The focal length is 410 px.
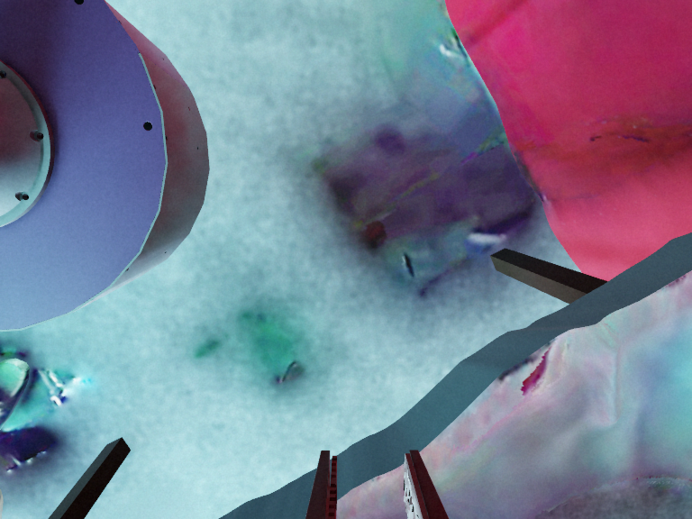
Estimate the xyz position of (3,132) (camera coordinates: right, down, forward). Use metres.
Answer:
(-0.439, -0.162, 0.530)

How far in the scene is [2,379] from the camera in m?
0.91

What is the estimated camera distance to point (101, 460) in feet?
2.96

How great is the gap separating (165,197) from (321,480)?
0.56 metres

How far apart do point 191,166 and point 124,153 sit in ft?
0.44

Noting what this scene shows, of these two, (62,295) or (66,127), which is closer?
(66,127)

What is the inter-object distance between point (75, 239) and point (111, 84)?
0.745 ft

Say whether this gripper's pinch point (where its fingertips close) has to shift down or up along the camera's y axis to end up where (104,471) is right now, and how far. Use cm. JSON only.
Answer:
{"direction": "down", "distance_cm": 35.9}

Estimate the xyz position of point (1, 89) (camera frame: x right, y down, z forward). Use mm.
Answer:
(-451, -222, 541)

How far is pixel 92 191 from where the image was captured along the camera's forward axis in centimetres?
59.6

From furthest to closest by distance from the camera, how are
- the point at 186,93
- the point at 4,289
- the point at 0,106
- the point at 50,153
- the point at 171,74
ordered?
the point at 186,93
the point at 171,74
the point at 4,289
the point at 50,153
the point at 0,106

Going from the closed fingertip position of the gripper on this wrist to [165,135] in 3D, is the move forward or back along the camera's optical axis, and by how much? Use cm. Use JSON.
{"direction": "forward", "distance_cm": 41.5}

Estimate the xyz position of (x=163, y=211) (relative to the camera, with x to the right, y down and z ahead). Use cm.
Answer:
(-27.6, -7.3, 62.5)

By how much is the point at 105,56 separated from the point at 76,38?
0.140 feet

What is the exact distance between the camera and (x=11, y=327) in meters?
0.62

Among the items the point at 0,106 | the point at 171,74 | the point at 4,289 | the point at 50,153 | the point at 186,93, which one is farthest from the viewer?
the point at 186,93

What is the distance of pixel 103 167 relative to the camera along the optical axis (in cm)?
59.2

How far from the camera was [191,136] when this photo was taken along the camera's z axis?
0.72 meters

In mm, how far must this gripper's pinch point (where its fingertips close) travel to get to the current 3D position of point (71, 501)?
883

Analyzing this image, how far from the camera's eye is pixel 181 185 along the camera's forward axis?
0.68 m

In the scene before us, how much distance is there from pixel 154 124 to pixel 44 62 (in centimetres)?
16.0

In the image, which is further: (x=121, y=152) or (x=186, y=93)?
(x=186, y=93)

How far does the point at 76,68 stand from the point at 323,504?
657 millimetres

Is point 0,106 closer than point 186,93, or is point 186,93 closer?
point 0,106

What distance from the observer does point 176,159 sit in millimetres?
636

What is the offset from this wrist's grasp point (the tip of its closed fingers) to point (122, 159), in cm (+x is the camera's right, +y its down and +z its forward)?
(-32.9, -23.5, 41.5)

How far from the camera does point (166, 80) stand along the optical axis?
65.3cm
